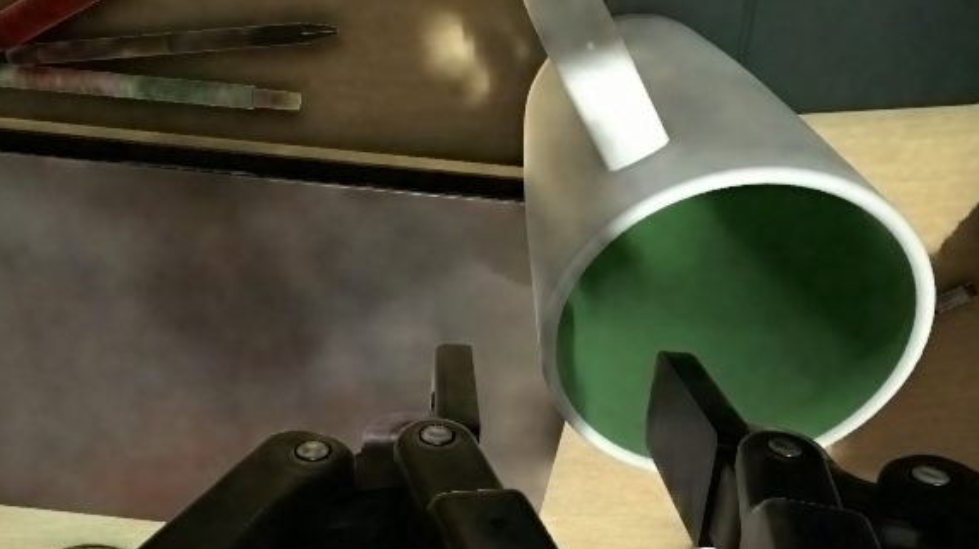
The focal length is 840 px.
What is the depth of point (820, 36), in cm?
29.5
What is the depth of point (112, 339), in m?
0.392
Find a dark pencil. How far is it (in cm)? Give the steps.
Location: (278, 35)
Opposite edges: (6, 56), (338, 30)
Size in the image = √((338 - 6)² + (56 - 30)²) = 333 px
Physical size ≈ 13.1 cm
Depth = focal length · physical size / size in the image = 840 · 13.1 / 333 = 33.0 cm
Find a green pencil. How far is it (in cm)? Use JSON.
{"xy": [88, 86], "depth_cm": 33.1}
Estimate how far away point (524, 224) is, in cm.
33.9
